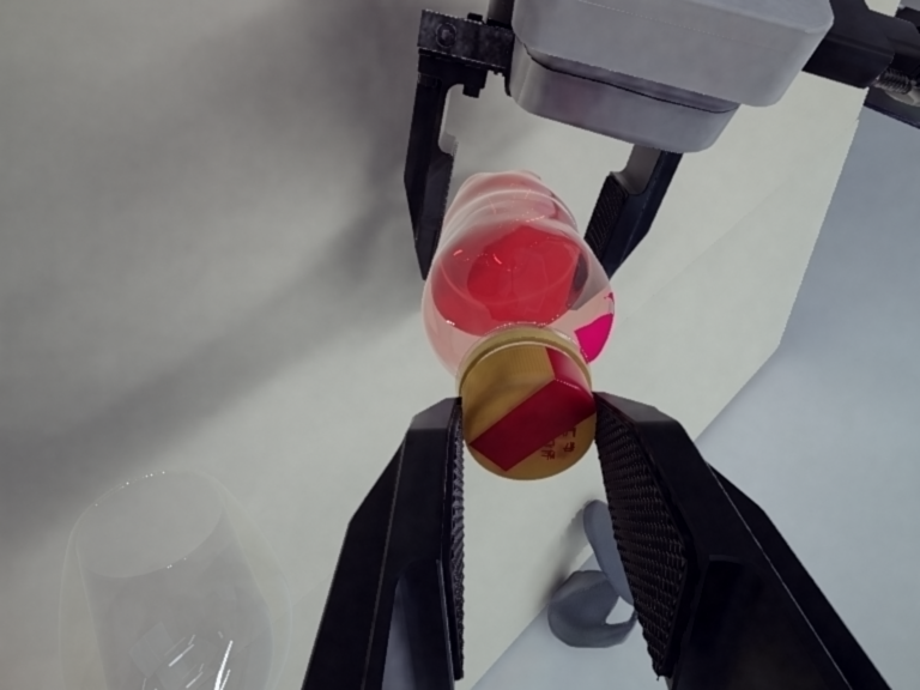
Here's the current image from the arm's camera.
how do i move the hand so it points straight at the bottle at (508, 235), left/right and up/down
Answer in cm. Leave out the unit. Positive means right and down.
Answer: [-0.1, -2.8]
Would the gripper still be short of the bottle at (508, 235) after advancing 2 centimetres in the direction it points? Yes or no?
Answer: Yes
